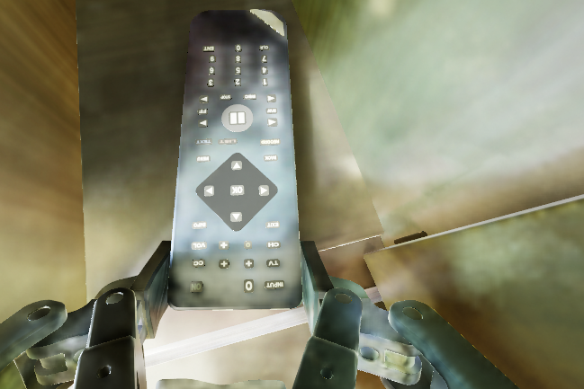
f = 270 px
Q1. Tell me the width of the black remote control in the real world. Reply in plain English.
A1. That'd be about 0.055 meters.

